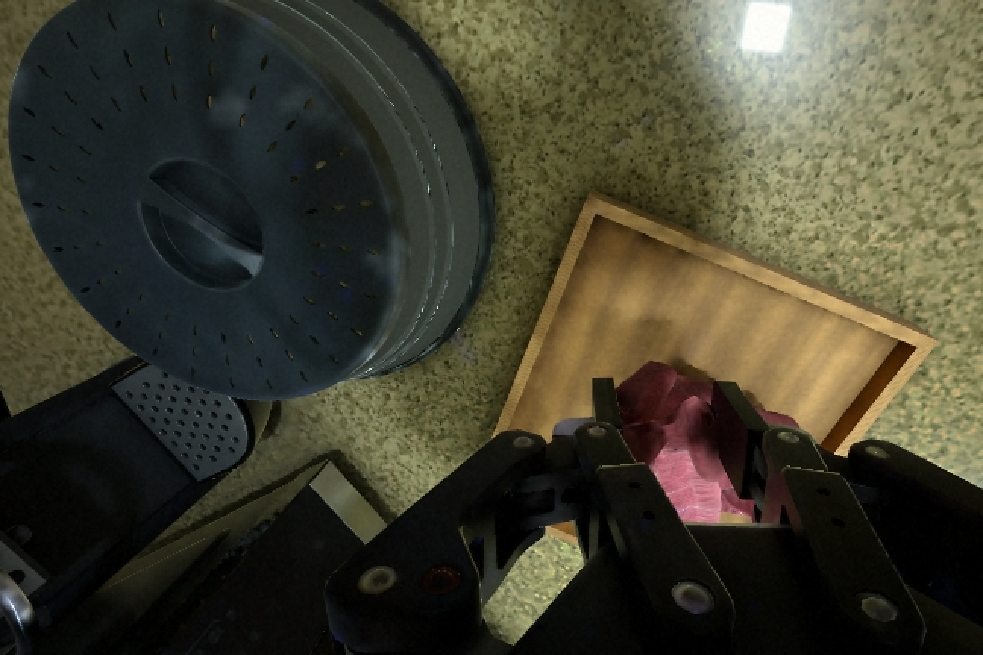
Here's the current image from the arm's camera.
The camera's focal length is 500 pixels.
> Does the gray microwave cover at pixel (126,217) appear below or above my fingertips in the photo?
above
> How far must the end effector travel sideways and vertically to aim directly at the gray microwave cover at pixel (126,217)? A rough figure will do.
10in to the left; 2in up
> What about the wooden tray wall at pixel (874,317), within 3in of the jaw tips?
no
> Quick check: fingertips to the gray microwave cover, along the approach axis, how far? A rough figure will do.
4in
